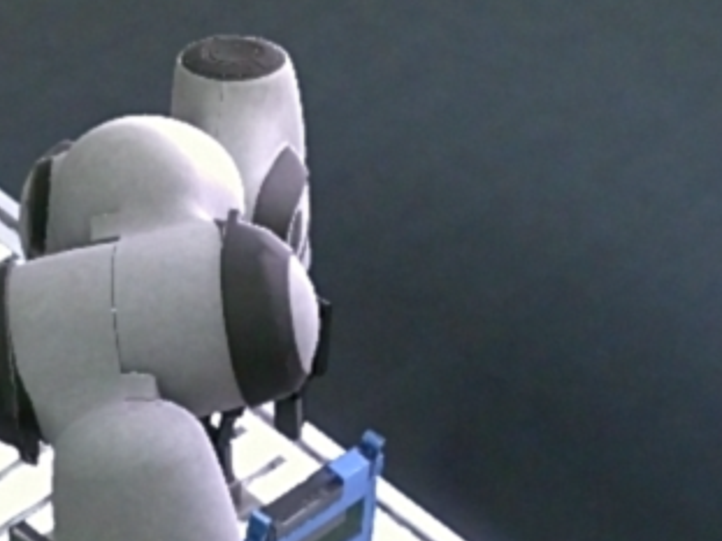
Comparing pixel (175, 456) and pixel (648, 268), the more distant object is pixel (648, 268).
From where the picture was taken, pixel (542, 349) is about 583 centimeters away.
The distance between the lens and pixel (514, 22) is 616 centimeters.
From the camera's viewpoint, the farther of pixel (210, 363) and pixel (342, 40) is pixel (342, 40).
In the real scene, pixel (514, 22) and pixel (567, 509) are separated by 66 centimeters, point to point.
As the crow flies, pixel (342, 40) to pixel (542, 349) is 46 centimeters.
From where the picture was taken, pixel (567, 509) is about 568 centimeters away.
